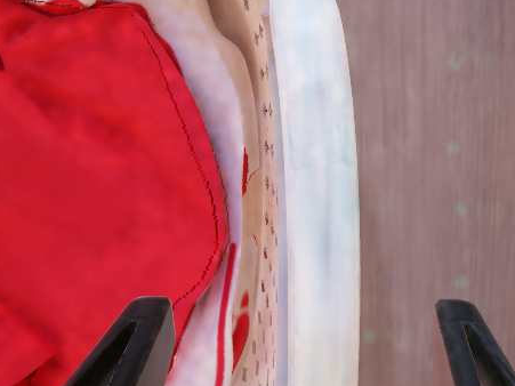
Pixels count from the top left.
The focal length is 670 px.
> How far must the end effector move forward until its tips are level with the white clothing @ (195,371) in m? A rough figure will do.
0.07 m
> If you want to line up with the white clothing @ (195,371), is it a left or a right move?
left
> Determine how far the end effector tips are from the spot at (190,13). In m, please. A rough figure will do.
0.14 m
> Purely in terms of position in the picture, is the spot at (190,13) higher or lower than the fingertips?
higher
